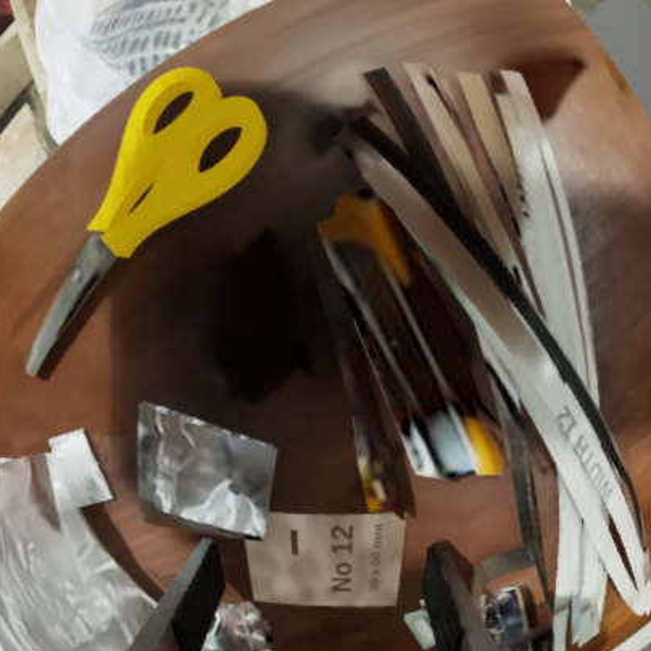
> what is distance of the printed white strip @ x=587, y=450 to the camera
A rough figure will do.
From the lens, the printed white strip @ x=587, y=450 is about 11 centimetres away.
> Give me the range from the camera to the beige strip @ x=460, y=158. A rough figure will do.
The camera depth at the beige strip @ x=460, y=158 is 11 centimetres.
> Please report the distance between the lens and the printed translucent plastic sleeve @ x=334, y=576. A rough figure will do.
The camera is separated from the printed translucent plastic sleeve @ x=334, y=576 by 12 centimetres.
